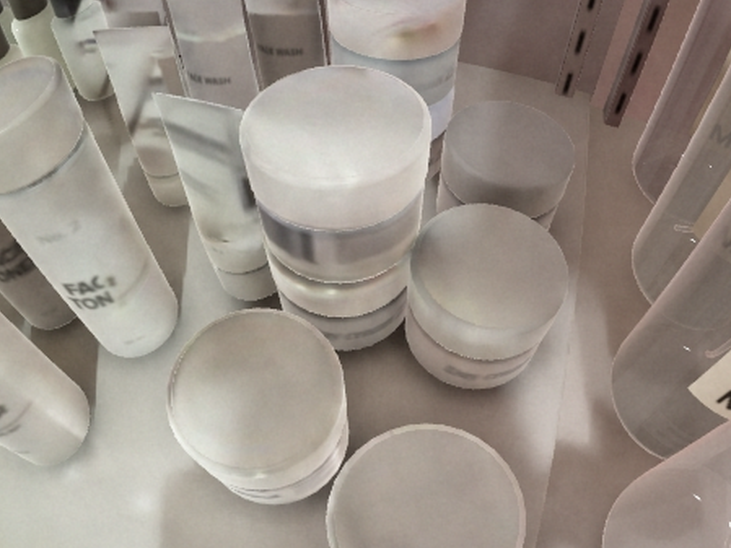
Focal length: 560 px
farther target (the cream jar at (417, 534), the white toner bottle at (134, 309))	the white toner bottle
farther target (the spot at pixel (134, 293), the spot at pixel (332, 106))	the spot at pixel (134, 293)
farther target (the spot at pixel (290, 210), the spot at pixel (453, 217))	the spot at pixel (453, 217)
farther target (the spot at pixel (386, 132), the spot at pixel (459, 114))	the spot at pixel (459, 114)
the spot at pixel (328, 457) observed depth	142 mm
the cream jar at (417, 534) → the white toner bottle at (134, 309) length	108 mm
